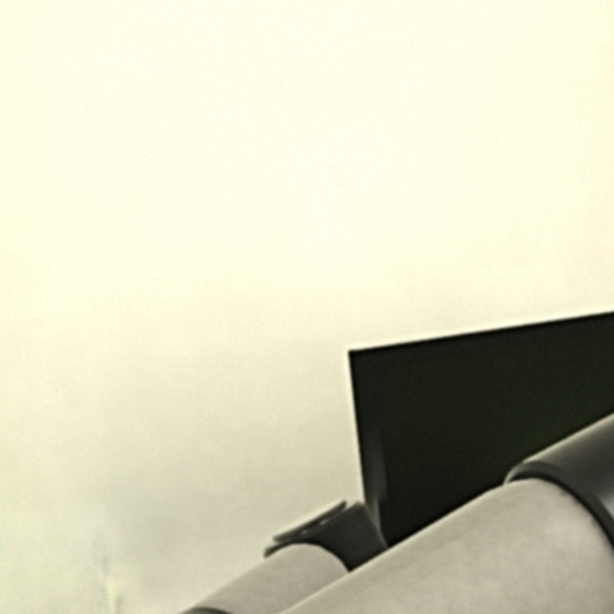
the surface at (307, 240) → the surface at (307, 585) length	3 feet
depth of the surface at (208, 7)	5 feet
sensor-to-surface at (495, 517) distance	2 feet
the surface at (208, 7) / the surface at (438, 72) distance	1 foot
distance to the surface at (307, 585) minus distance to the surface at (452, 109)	-3 feet
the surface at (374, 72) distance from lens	5 feet
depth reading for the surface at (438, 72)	5 feet
